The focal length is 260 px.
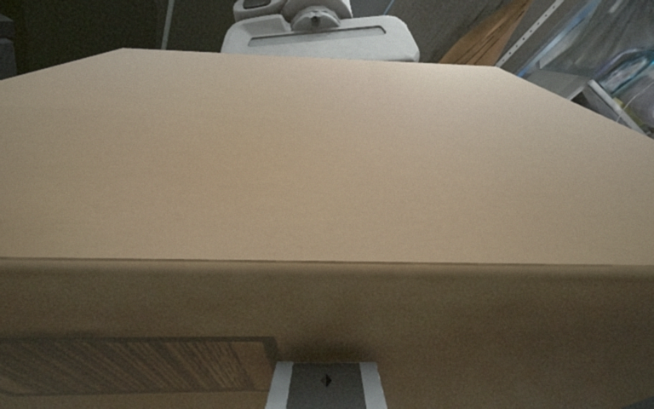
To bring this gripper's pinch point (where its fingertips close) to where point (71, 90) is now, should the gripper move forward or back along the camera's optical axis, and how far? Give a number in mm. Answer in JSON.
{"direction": "forward", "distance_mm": 41}

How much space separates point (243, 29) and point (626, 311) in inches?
13.11

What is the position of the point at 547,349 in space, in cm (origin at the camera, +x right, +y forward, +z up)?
(6.7, 7.8, -4.4)

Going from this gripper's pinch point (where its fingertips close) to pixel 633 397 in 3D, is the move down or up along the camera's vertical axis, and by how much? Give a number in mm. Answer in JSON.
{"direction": "down", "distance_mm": 32}

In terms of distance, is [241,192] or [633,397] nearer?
[241,192]

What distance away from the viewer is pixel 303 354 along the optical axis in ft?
0.250

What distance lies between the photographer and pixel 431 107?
12.6 cm

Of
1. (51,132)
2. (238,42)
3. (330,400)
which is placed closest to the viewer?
(330,400)

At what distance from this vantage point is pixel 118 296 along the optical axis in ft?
0.181

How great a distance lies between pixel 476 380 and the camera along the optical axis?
9.5 cm

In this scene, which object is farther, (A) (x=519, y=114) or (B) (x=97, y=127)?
(A) (x=519, y=114)

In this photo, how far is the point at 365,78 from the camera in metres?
0.163

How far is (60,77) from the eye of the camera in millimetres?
135

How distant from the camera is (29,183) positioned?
0.216ft

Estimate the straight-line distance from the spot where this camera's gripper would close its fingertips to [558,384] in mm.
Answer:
94

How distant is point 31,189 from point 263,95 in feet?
0.304

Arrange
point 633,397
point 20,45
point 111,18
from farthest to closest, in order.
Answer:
point 111,18 > point 20,45 > point 633,397

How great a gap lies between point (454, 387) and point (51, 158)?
157mm

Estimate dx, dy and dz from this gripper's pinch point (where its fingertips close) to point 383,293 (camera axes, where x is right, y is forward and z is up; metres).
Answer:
(0.013, -0.022, 0.033)

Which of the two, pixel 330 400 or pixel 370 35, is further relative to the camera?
pixel 370 35

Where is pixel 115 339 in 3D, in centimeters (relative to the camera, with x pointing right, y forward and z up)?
(-5.6, 6.7, -3.6)

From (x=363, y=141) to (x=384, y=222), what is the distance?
0.042 m

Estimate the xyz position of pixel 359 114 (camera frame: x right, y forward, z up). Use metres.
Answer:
(0.015, 0.114, 0.040)

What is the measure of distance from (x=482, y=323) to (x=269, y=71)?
173 millimetres

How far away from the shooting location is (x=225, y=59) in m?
0.187

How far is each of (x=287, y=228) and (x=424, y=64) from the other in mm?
210

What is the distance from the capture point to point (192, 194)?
6.6 cm
